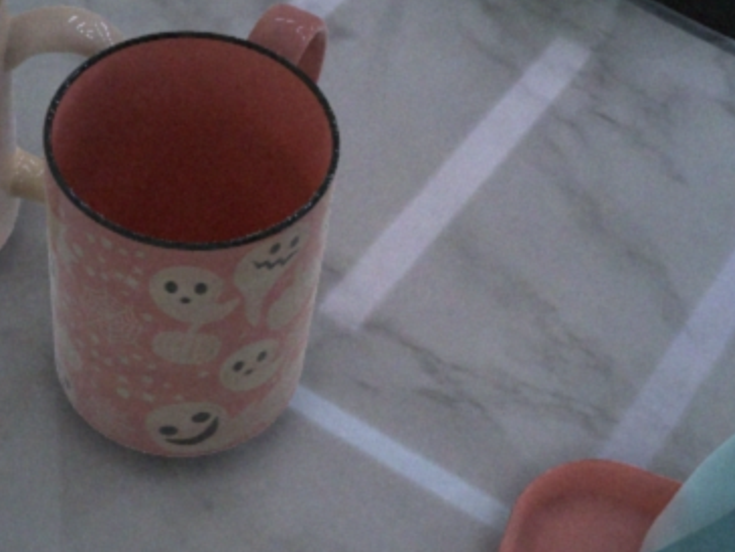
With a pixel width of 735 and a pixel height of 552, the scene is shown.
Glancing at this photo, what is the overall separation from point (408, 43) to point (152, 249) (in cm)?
26.7

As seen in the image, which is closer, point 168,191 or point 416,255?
point 168,191

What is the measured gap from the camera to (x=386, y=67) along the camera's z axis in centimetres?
65.5

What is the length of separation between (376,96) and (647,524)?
0.218m

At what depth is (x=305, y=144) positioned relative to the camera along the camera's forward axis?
1.607ft

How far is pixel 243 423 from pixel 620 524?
0.439 feet

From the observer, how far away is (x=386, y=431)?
542 millimetres

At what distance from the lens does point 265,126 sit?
0.502 m

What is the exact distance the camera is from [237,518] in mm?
513

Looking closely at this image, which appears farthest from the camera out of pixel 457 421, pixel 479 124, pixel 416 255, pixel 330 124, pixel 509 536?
pixel 479 124

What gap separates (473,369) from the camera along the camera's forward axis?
1.849ft

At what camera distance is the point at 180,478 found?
52.0cm

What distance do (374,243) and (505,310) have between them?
5.7cm

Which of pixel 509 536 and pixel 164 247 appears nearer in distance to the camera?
pixel 164 247

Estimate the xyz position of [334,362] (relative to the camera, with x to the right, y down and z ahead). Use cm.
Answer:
(-1.2, 3.1, 55.7)

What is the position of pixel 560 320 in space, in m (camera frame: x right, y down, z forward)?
(0.073, 0.017, 0.583)

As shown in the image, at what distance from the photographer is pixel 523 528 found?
52.0cm

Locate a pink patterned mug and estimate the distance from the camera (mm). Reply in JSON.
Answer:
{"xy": [186, 189], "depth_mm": 534}
